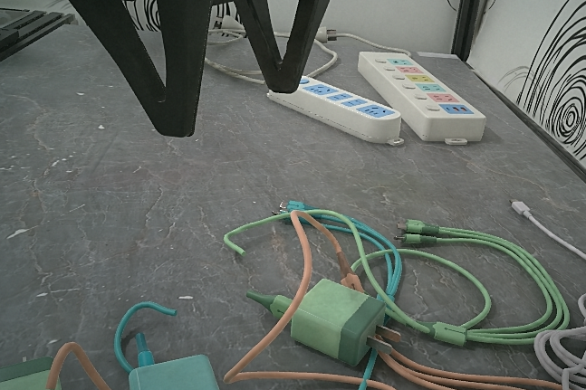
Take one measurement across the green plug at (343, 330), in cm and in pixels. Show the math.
Physical size ~ 4.3 cm
Edge pixels: (332, 357), (361, 293)
Size in pixels = sqrt((361 - 332)**2 + (357 - 293)**2) = 70 px
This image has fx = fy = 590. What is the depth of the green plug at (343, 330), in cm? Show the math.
Depth = focal length * physical size / size in pixels = 590 * 4.3 / 70 = 36.2 cm
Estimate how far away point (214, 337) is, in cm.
35.7
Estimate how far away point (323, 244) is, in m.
0.46
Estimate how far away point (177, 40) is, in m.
0.21
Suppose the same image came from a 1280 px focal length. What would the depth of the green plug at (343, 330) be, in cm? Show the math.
Depth = focal length * physical size / size in pixels = 1280 * 4.3 / 70 = 78.6 cm
